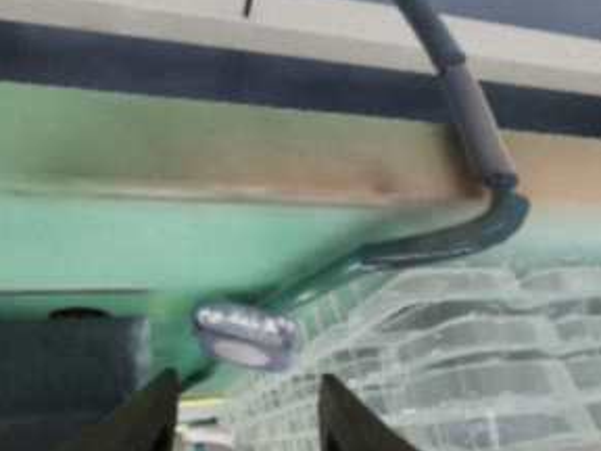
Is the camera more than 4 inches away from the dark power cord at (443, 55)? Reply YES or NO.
YES
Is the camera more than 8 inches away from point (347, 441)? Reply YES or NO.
NO
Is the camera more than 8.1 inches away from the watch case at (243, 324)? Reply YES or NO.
NO
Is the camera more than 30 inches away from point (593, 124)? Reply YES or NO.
YES
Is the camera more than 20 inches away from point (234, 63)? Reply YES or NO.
YES
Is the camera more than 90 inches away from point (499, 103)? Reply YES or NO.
NO
